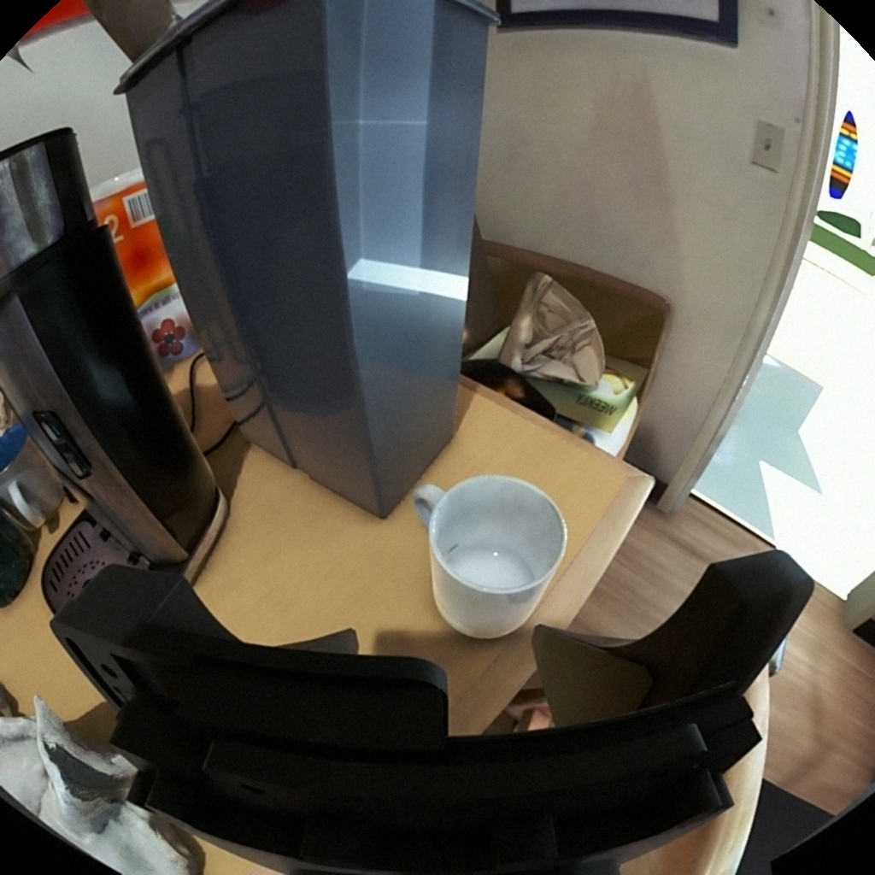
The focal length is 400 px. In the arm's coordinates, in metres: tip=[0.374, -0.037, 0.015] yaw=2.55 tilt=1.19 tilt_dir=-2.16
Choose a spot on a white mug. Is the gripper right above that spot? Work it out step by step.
White mug: at (490, 559)
Going straight down, the gripper lands at: (443, 683)
Offset right in the image ≈ 0.036 m
Offset up in the image ≈ 0.090 m
Image right, in the arm's axes = (cos(yaw), sin(yaw)) = (cos(2.55), sin(2.55)) = (-0.830, 0.558)
Image up, in the arm's axes = (-sin(yaw), cos(yaw)) = (-0.558, -0.830)
Move = offset right × image right + offset up × image up = 0.036 × (-0.830, 0.558) + 0.090 × (-0.558, -0.830) = (-0.080, -0.055) m
Target = tip + move = (0.374, -0.037) + (-0.080, -0.055) = (0.294, -0.092) m
Length of the move = √((-0.080)² + (-0.055)²) = 0.097 m
Lined up (within 0.02 m)? 0.097 ≥ 0.02, so no
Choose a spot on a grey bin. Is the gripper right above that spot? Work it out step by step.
Grey bin: at (360, 151)
Going straight down, the gripper lands at: (443, 683)
Offset right in the image ≈ -0.033 m
Offset up in the image ≈ 0.131 m
Image right, in the arm's axes = (cos(yaw), sin(yaw)) = (cos(2.55), sin(2.55)) = (-0.830, 0.558)
Image up, in the arm's axes = (-sin(yaw), cos(yaw)) = (-0.558, -0.830)
Move = offset right × image right + offset up × image up = -0.033 × (-0.830, 0.558) + 0.131 × (-0.558, -0.830) = (-0.046, -0.127) m
Target = tip + move = (0.374, -0.037) + (-0.046, -0.127) = (0.328, -0.164) m
Length of the move = √((-0.046)² + (-0.127)²) = 0.135 m
Lined up (within 0.02 m)? 0.135 ≥ 0.02, so no
